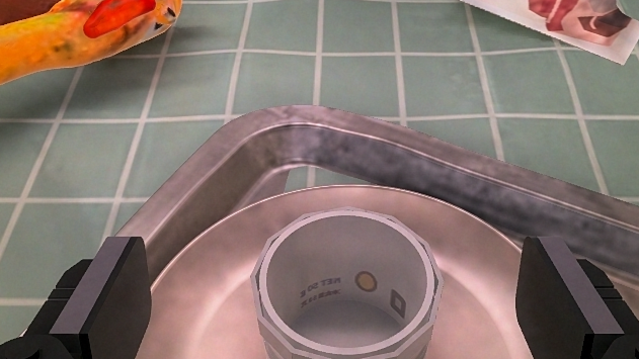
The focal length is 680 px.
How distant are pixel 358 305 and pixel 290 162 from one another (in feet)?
0.251

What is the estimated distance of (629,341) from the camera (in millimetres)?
109

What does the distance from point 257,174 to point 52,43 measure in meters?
0.105

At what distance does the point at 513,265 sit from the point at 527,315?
0.270 ft

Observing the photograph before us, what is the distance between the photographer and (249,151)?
10.49 inches

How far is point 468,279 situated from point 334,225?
6.3cm

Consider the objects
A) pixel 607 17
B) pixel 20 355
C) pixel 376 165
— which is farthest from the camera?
pixel 607 17

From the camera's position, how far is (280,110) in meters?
0.277

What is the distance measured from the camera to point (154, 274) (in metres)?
0.231

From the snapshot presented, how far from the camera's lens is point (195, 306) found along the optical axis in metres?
0.225

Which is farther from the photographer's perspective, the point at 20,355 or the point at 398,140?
the point at 398,140

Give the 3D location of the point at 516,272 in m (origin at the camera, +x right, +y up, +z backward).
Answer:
(0.066, -0.031, -0.224)

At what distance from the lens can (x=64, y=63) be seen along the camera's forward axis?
0.972 feet

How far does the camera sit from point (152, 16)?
0.305m

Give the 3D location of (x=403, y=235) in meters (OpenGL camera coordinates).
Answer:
(0.023, -0.015, -0.186)

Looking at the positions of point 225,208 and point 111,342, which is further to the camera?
point 225,208

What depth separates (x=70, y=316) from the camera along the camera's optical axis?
0.118 m
